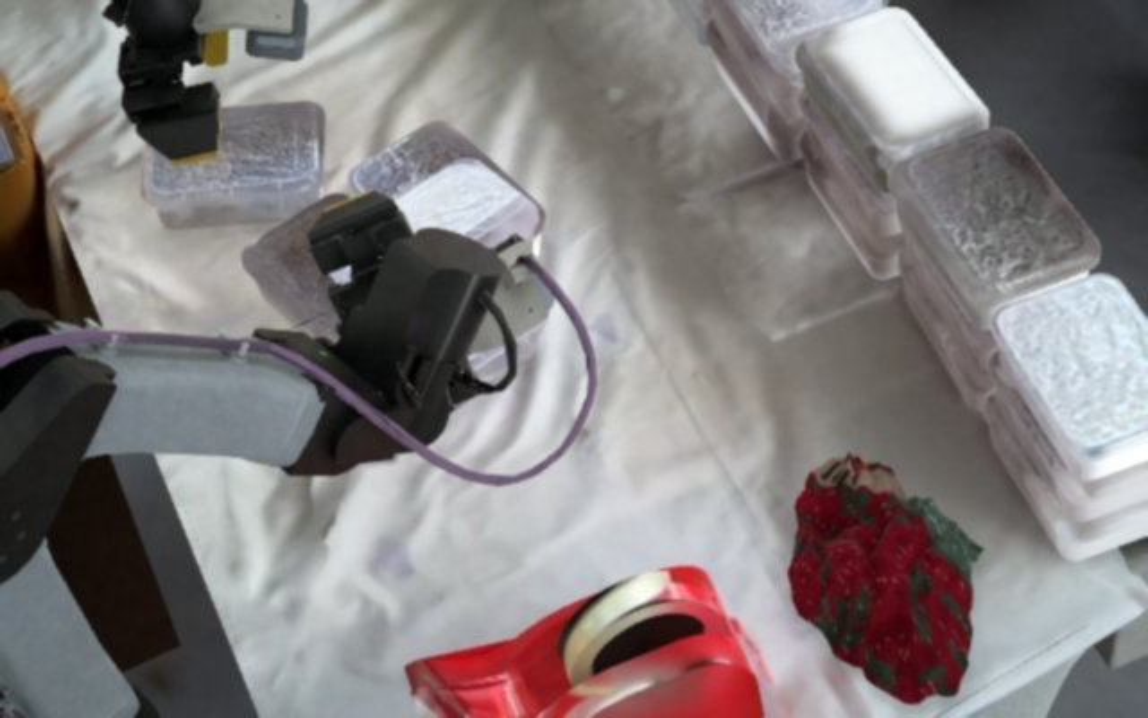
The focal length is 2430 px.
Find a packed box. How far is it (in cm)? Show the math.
Position in the image: (967, 219)
Endpoints: (929, 263), (1049, 177)
Span in the image = sqrt((1049 - 929)**2 + (263 - 177)**2) = 148 px
Actual span ~ 9.8 cm
Distance = focal length * actual span / span in the image = 2430 * 9.8 / 148 = 160.9 cm
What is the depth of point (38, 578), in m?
1.260
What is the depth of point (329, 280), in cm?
167.9
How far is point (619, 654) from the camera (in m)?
1.490
